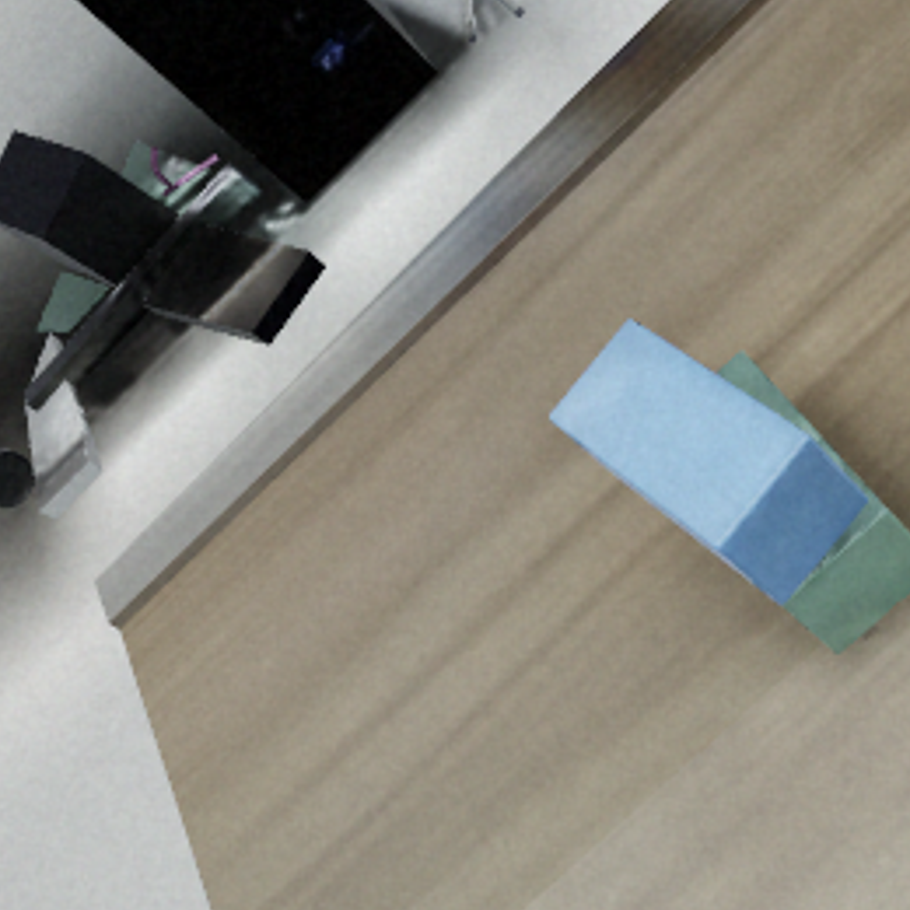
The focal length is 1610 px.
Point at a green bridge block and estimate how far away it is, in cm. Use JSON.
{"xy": [855, 596], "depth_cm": 33.6}
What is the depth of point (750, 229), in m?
0.421
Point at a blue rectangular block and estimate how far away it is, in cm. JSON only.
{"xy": [761, 470], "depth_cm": 30.9}
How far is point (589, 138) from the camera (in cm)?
46.7
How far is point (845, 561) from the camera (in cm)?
32.8
